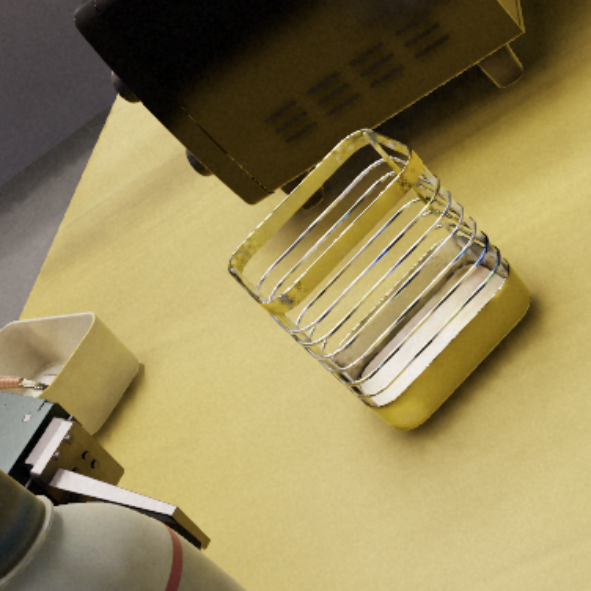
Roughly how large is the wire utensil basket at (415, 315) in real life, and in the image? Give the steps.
Actual size ~ 12.4 cm
Edge pixels: (295, 188), (477, 366)
Apparent size = sqrt((477 - 295)**2 + (366 - 188)**2) = 255 px
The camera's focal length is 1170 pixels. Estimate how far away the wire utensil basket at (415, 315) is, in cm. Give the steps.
Distance = focal length * actual size / apparent size = 1170 * 12.4 / 255 = 56.9 cm
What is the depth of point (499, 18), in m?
0.699
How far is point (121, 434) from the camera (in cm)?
75.3
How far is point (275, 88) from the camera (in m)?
0.736
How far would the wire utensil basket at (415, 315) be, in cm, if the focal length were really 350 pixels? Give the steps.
Distance = focal length * actual size / apparent size = 350 * 12.4 / 255 = 17.0 cm
